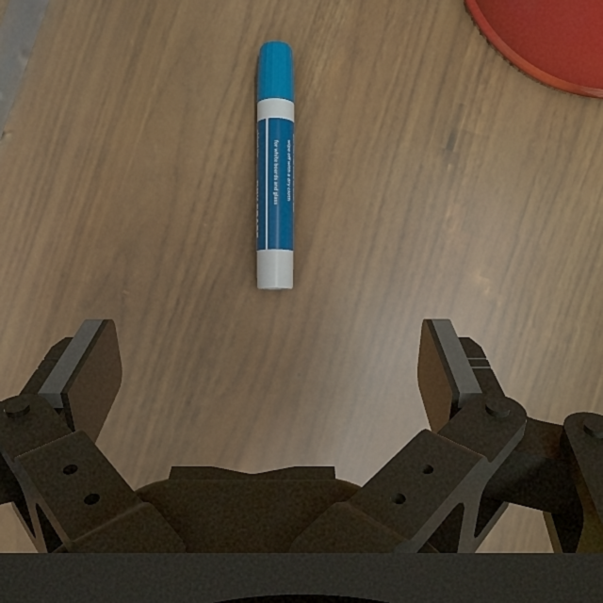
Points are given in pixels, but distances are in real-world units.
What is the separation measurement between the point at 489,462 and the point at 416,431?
7.99 inches

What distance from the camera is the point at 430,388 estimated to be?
0.526 ft

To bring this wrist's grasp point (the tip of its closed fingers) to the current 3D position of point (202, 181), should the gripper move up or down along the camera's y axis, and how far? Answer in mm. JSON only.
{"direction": "up", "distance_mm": 72}

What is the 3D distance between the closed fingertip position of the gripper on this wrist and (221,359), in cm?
14.0

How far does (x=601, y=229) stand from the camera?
12.53 inches

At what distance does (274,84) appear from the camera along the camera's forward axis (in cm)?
30.3

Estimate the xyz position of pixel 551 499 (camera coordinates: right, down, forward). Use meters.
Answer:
(0.052, 0.041, 0.128)

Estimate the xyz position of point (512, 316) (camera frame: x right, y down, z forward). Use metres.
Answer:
(0.108, 0.007, 0.316)

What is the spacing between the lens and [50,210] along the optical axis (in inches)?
12.53

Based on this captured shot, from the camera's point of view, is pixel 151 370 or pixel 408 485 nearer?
pixel 408 485

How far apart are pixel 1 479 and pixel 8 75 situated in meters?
0.263

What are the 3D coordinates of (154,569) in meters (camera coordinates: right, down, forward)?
(-0.004, 0.007, 0.017)

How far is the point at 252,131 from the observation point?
1.051 feet

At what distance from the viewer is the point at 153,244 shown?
0.318 metres

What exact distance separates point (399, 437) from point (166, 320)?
0.437 feet

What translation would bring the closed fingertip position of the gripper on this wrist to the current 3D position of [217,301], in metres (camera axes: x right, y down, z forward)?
(-0.034, -0.010, 0.137)

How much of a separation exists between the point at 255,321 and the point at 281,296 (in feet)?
0.060

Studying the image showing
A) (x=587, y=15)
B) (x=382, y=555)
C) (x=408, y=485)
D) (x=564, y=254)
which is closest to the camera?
(x=382, y=555)

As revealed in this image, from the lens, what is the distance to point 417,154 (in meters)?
0.320

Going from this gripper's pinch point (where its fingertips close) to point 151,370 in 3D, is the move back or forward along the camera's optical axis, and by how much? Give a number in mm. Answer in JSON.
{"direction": "forward", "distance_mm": 135}

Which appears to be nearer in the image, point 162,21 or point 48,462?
point 48,462

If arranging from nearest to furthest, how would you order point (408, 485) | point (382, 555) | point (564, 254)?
point (382, 555)
point (408, 485)
point (564, 254)

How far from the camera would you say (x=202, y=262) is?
31.7 cm

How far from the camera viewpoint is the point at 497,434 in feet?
0.402

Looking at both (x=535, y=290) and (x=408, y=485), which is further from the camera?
(x=535, y=290)

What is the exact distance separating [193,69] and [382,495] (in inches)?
10.91
